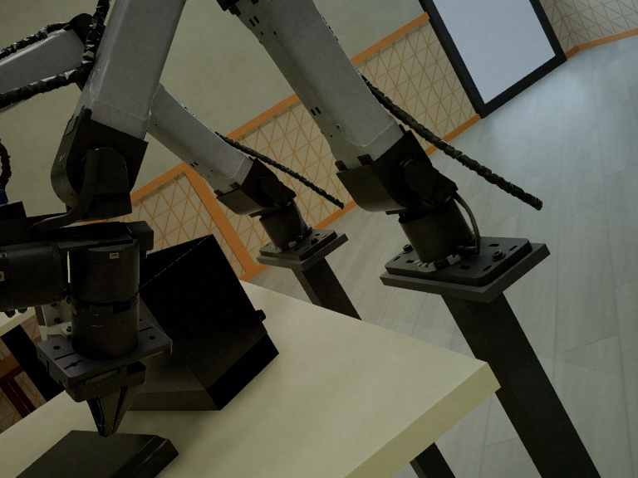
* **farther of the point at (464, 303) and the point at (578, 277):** The point at (578, 277).
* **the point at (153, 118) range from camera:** 1116 millimeters.
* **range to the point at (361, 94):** 769 millimeters.
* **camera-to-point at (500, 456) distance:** 1816 millimeters.
